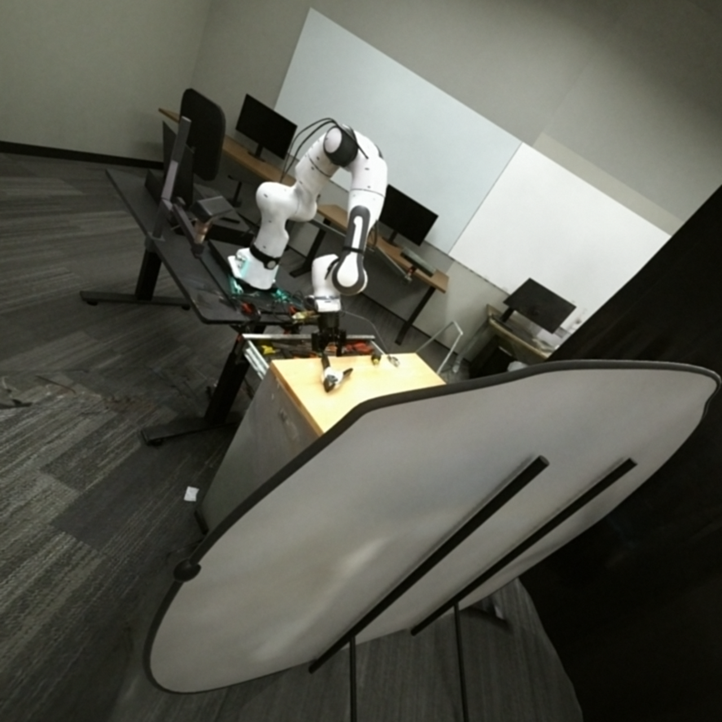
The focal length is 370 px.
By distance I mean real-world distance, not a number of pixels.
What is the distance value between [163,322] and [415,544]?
203.9cm

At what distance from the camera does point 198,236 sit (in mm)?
903

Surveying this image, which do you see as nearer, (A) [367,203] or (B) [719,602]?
(A) [367,203]

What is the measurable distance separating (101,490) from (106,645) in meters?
0.510

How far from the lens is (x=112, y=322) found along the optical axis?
2070mm

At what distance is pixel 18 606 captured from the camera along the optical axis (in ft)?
3.403

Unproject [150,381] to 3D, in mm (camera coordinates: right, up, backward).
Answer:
(-1061, -101, -1884)

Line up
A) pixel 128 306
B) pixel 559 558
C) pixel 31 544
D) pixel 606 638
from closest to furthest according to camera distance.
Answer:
pixel 31 544
pixel 606 638
pixel 559 558
pixel 128 306

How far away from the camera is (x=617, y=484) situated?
4.215 ft

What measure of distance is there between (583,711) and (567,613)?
0.359 metres

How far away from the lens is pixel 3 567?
1082mm

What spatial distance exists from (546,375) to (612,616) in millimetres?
1730

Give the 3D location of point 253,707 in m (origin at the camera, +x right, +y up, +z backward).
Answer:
(-0.321, -1.035, -1.119)

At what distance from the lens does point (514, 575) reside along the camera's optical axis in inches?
68.47

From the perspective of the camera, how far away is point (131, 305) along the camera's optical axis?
2.259 m

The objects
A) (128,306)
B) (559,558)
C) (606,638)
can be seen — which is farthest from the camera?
(128,306)

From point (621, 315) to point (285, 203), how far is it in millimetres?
1908

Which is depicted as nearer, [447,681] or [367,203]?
[367,203]

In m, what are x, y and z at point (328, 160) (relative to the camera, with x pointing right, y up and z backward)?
(-0.106, 0.653, -1.218)

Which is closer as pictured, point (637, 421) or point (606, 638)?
point (637, 421)

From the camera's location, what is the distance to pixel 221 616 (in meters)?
0.738

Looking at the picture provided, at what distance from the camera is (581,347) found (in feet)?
7.365

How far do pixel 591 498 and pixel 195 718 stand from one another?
4.205 ft
